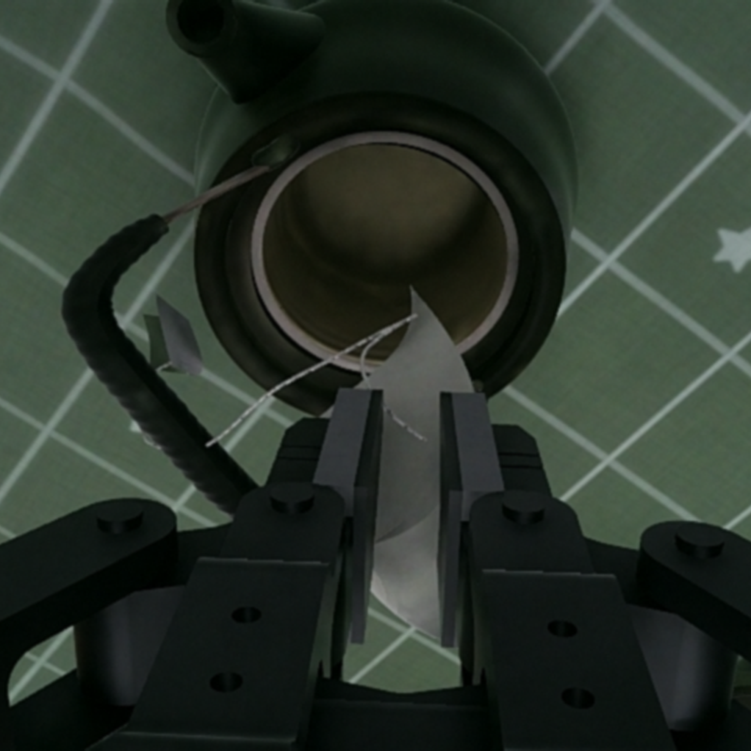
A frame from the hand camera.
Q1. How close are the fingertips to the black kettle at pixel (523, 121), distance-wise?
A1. The distance from the fingertips to the black kettle at pixel (523, 121) is 8.8 cm.

